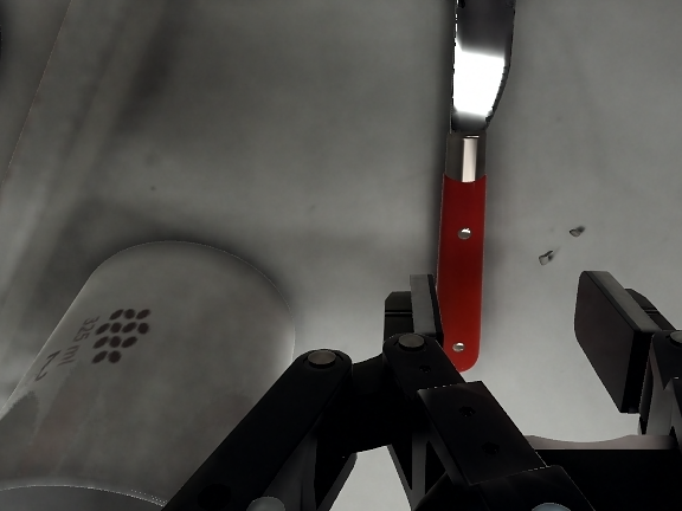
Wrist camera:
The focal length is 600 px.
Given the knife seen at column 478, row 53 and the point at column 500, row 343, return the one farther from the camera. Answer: the point at column 500, row 343
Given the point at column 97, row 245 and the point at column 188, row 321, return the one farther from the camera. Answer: the point at column 97, row 245
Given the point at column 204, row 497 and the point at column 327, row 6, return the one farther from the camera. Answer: the point at column 327, row 6
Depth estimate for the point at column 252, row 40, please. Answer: 17.3 cm
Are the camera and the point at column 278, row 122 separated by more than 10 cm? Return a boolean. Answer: true
